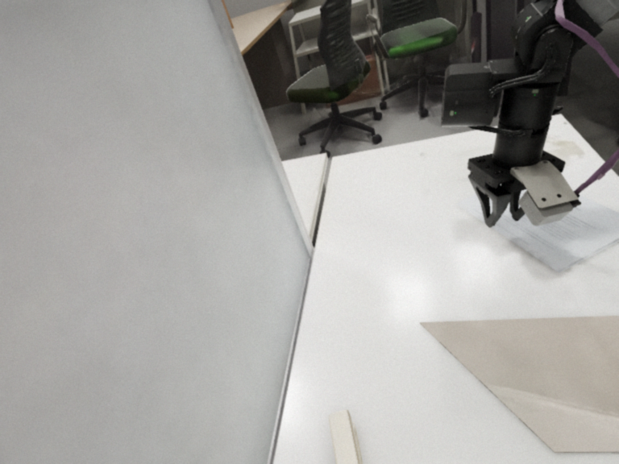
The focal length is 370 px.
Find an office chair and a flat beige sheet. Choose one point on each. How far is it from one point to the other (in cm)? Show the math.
Office chair: pixel (349, 67), depth ≈ 224.9 cm
Flat beige sheet: pixel (578, 381), depth ≈ 38.9 cm
Offset across the image ≈ 115.2 cm
Depth offset = 224.9 - 38.9 = 186.0 cm
Distance = √(offset across the image² + depth offset²) = √(115.2² + 186.0²) = 218.8 cm
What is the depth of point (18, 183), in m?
0.193
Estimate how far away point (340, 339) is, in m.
0.513
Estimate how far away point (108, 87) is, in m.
0.260
